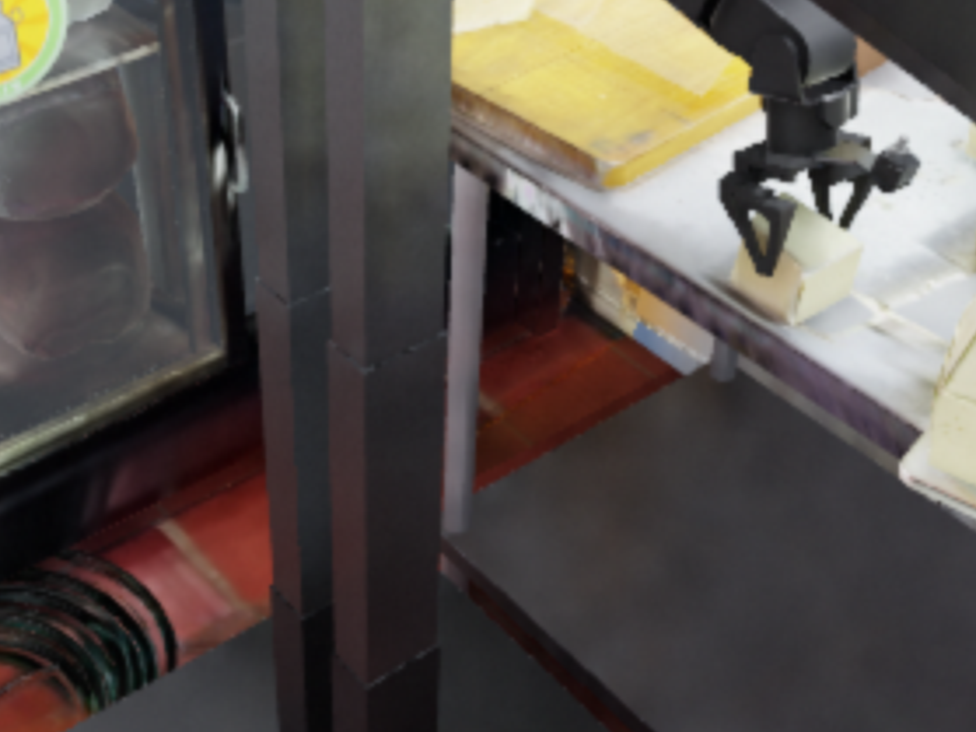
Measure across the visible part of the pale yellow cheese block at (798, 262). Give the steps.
Real size: about 8.8 cm
Opposite edges: (768, 308), (826, 220)
Apparent size = sqrt((826 - 768)^2 + (308 - 220)^2) = 105 px
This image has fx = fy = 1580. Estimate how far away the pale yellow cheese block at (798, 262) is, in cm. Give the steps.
Distance from the camera = focal length * real size / apparent size = 1580 * 8.8 / 105 = 132.4 cm
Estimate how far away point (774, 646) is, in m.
1.91
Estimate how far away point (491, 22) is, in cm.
165.2
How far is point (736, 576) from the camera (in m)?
2.00
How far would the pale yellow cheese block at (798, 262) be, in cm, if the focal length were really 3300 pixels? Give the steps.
Distance from the camera = focal length * real size / apparent size = 3300 * 8.8 / 105 = 276.6 cm
